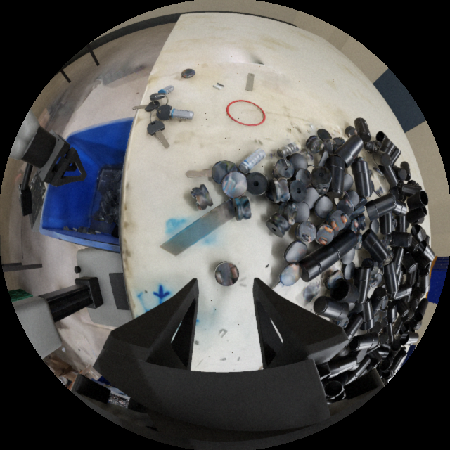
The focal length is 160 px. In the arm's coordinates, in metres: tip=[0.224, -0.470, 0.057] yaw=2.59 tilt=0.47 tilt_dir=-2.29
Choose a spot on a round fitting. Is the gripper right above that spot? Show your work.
Round fitting: pixel (223, 270)
Where the gripper would land: (224, 280)
Gap right in the image: about 0.000 m
Gap up in the image: about 0.008 m
Image right, in the arm's axes = (cos(yaw), sin(yaw)) = (cos(2.59), sin(2.59)) = (-0.852, 0.524)
Image up, in the arm's axes = (-sin(yaw), cos(yaw)) = (-0.524, -0.852)
Move = gap right * image right + gap up * image up = 0.000 * (-0.852, 0.524) + 0.008 * (-0.524, -0.852) = (-0.004, -0.007) m
Goal = tip + move = (0.224, -0.470) + (-0.004, -0.007) = (0.220, -0.477) m
Distance to move = sqrt((-0.004)^2 + (-0.007)^2) = 0.008 m
Lined up (within 0.02 m)? 0.008 < 0.02, so yes
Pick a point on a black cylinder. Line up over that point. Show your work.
Black cylinder: pixel (374, 210)
Where the gripper would land: (224, 280)
Gap right in the image: about 0.182 m
Gap up in the image: about 0.061 m
Image right, in the arm's axes = (cos(yaw), sin(yaw)) = (cos(2.59), sin(2.59)) = (-0.852, 0.524)
Image up, in the arm's axes = (-sin(yaw), cos(yaw)) = (-0.524, -0.852)
Move = gap right * image right + gap up * image up = 0.182 * (-0.852, 0.524) + 0.061 * (-0.524, -0.852) = (-0.187, 0.043) m
Goal = tip + move = (0.224, -0.470) + (-0.187, 0.043) = (0.037, -0.427) m
Distance to move = sqrt((-0.187)^2 + 0.043^2) = 0.192 m
Lined up to begin with (within 0.02 m)? 0.192 >= 0.02, so no
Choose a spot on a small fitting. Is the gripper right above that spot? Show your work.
Small fitting: pixel (259, 178)
Where the gripper would land: (224, 280)
Gap right in the image: about 0.029 m
Gap up in the image: about 0.084 m
Image right, in the arm's axes = (cos(yaw), sin(yaw)) = (cos(2.59), sin(2.59)) = (-0.852, 0.524)
Image up, in the arm's axes = (-sin(yaw), cos(yaw)) = (-0.524, -0.852)
Move = gap right * image right + gap up * image up = 0.029 * (-0.852, 0.524) + 0.084 * (-0.524, -0.852) = (-0.069, -0.056) m
Goal = tip + move = (0.224, -0.470) + (-0.069, -0.056) = (0.155, -0.526) m
Distance to move = sqrt((-0.069)^2 + (-0.056)^2) = 0.089 m
Lined up (within 0.02 m)? 0.089 >= 0.02, so no
